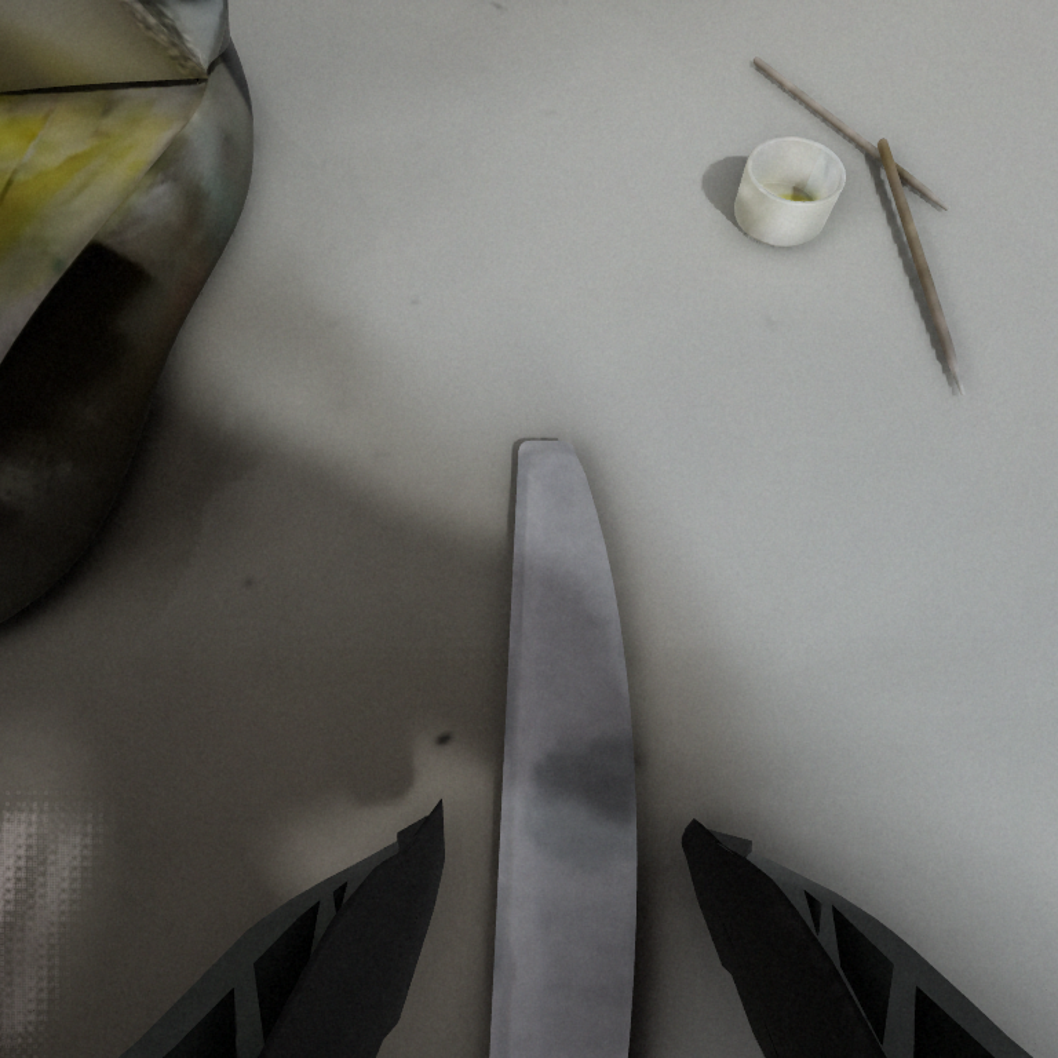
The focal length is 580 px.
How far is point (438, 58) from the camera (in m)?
0.229
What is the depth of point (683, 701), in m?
0.139
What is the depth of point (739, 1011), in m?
0.117
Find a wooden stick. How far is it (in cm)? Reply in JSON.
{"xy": [885, 156], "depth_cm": 20.2}
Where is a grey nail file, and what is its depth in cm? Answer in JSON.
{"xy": [547, 879], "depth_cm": 12.1}
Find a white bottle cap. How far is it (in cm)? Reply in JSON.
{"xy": [806, 182], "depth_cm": 19.8}
